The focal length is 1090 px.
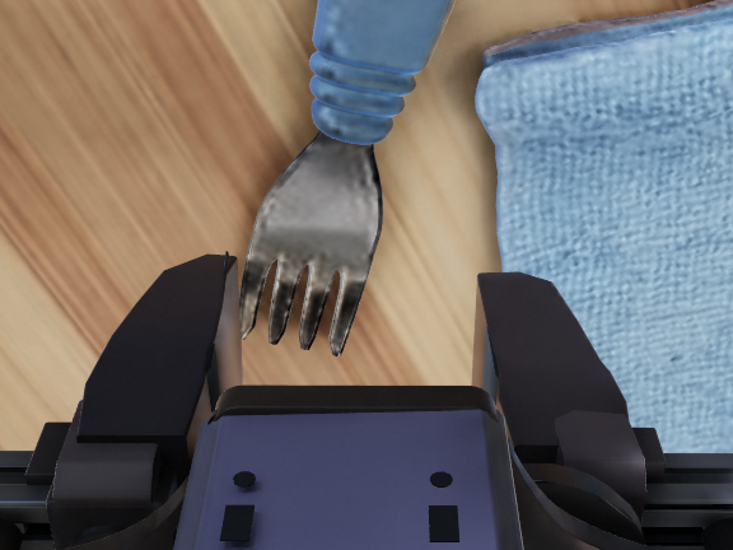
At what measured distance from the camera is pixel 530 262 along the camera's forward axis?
0.732 ft

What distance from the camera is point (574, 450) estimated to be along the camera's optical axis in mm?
128

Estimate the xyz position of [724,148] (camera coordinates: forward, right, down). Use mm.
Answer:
(210, 69, -24)

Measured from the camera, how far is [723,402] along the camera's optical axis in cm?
24.3

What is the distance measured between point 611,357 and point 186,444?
12.8 centimetres

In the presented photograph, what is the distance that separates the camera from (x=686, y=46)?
0.20 metres

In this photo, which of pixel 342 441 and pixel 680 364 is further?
pixel 680 364

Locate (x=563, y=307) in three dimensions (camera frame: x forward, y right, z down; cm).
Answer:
(15.8, 2.8, 0.5)

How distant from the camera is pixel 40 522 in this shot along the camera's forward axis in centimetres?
13.5

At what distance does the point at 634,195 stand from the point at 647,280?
0.02m

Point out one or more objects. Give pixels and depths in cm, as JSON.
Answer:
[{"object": "fork", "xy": [330, 181], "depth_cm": 21.3}]

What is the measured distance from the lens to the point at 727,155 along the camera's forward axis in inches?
8.33

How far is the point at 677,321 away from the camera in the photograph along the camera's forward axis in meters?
0.23

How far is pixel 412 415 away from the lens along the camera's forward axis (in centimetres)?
10.2

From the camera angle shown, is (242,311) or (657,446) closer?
(657,446)

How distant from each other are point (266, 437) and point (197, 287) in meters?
0.06

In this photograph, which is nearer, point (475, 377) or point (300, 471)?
point (300, 471)

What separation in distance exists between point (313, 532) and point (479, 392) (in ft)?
0.08
